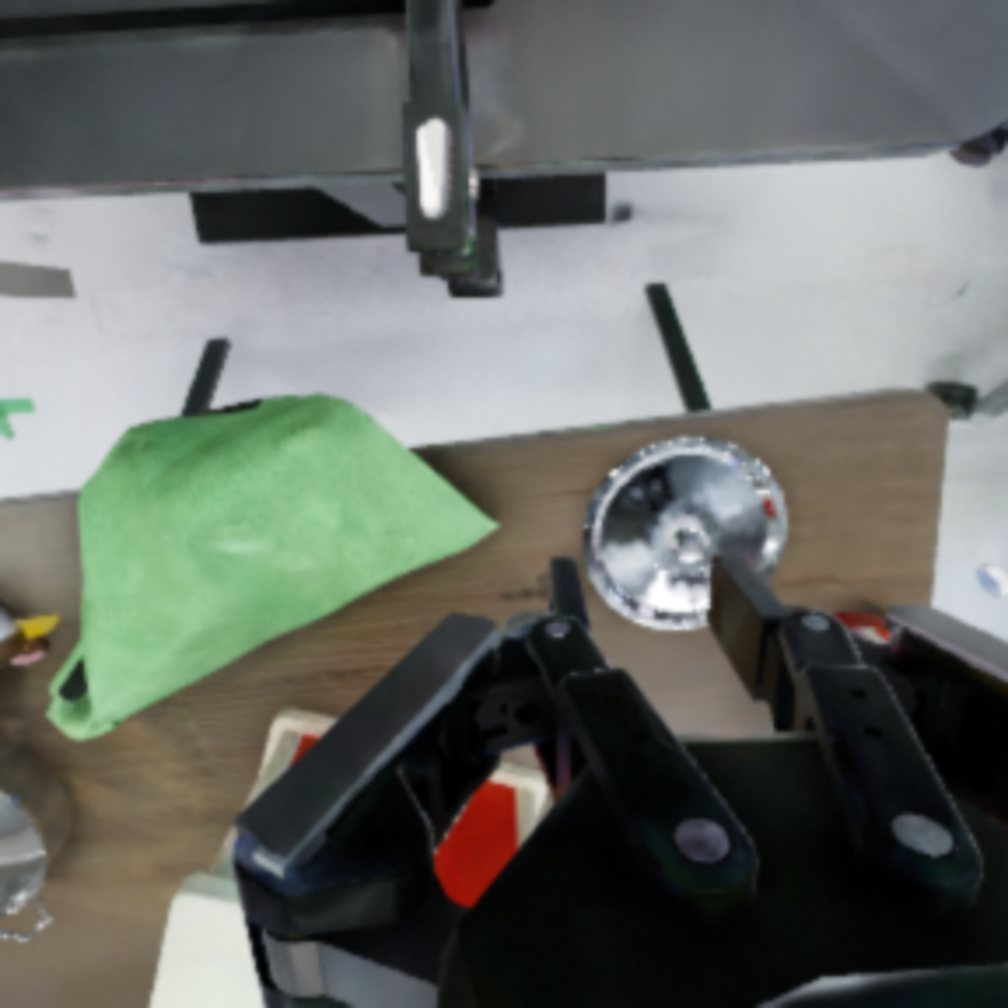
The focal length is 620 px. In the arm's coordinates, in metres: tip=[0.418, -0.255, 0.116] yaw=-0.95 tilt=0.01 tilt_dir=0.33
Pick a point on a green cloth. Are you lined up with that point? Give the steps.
Green cloth: pixel (215, 533)
Going straight down, the gripper lands at: (589, 473)
Offset right in the picture ≈ -0.166 m
Offset up in the picture ≈ -0.017 m
Picture right, in the arm's axes = (cos(yaw), sin(yaw)) = (cos(-0.95), sin(-0.95)) = (0.582, -0.813)
Picture up, in the arm's axes = (-sin(yaw), cos(yaw)) = (0.813, 0.582)
Move = offset right × picture right + offset up × picture up = -0.166 × (0.582, -0.813) + (-0.017) × (0.813, 0.582) = (-0.110, 0.125) m
Goal = tip + move = (0.418, -0.255) + (-0.110, 0.125) = (0.308, -0.130) m
Length of the move = √((-0.110)² + 0.125²) = 0.167 m
Lined up (within 0.02 m)? 0.167 ≥ 0.02, so no
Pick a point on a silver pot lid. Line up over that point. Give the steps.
Silver pot lid: pixel (722, 505)
Going straight down, the gripper lands at: (589, 473)
Offset right in the picture ≈ 0.063 m
Offset up in the picture ≈ -0.017 m
Picture right, in the arm's axes = (cos(yaw), sin(yaw)) = (cos(-0.95), sin(-0.95)) = (0.582, -0.813)
Picture up, in the arm's axes = (-sin(yaw), cos(yaw)) = (0.813, 0.582)
Move = offset right × picture right + offset up × picture up = 0.063 × (0.582, -0.813) + (-0.017) × (0.813, 0.582) = (0.023, -0.061) m
Goal = tip + move = (0.418, -0.255) + (0.023, -0.061) = (0.441, -0.316) m
Length of the move = √(0.023² + (-0.061)²) = 0.065 m
Lined up already (within 0.02 m)? 0.065 ≥ 0.02, so no
